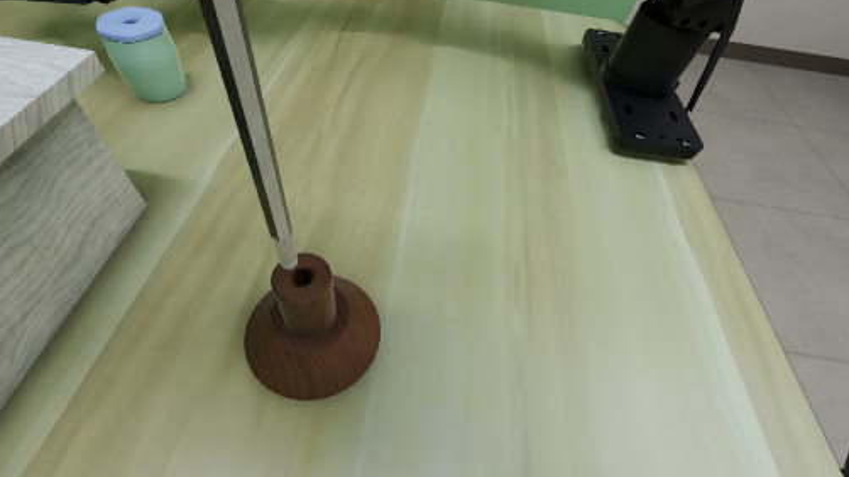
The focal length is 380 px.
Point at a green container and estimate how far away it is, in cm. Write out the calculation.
Location: (151, 75)
Opposite edges: (138, 40), (155, 103)
Size in the image = √((155 − 138)² + (103 − 40)²) = 65 px
True size ≈ 5.0 cm
Depth = focal length × true size ÷ size in the image = 380 × 5.0 ÷ 65 = 29.2 cm
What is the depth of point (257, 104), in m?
0.090
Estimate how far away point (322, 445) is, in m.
0.179
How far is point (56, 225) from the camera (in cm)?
19.0
